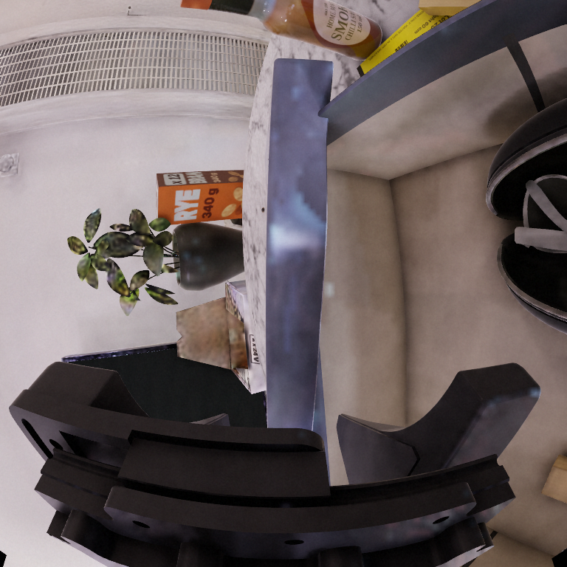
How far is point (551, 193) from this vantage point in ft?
0.34

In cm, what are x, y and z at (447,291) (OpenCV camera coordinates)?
(12.1, 0.6, 19.1)

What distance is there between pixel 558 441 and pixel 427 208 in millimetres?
194

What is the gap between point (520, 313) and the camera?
0.457 ft

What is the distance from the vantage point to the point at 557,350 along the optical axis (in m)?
0.12

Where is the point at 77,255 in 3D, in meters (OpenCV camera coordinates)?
(-0.703, -0.095, 0.821)

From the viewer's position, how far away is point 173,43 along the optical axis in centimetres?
80.6

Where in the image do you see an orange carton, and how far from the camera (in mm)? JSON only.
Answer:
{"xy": [215, 194], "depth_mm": 597}

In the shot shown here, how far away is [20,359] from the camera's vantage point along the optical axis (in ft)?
2.30

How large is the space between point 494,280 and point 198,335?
2.216 feet

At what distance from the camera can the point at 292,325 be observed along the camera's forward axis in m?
0.14

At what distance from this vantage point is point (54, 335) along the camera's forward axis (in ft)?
2.54

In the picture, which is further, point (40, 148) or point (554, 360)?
point (40, 148)

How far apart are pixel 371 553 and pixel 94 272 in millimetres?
729

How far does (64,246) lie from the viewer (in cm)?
79.8

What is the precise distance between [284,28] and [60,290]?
100.7cm

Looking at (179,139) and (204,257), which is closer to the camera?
(204,257)

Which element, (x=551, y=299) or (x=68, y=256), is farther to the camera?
(x=68, y=256)

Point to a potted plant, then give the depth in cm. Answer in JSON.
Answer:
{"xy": [220, 260], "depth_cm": 66.7}
